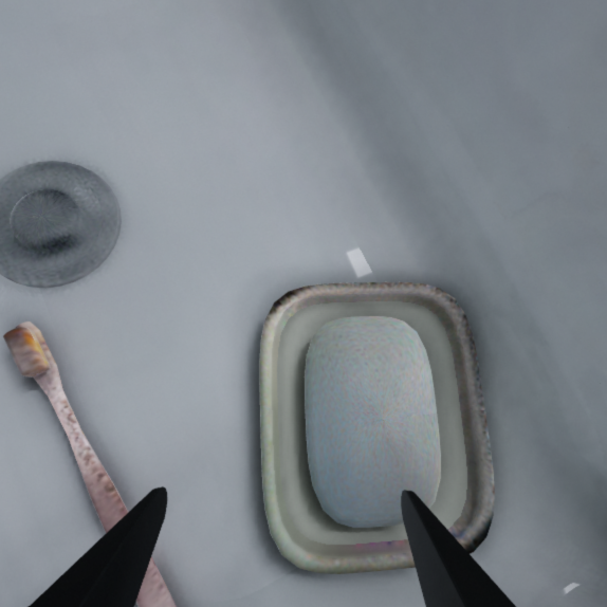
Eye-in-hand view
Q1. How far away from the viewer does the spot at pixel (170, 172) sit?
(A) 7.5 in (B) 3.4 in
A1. (A)

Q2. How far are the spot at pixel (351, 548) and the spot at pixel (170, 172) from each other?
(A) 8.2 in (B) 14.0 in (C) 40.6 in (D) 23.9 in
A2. (A)

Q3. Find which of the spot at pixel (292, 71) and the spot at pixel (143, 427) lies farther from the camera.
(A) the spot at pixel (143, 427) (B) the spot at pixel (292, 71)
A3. (B)

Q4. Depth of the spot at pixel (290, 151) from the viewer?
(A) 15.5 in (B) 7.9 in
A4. (B)

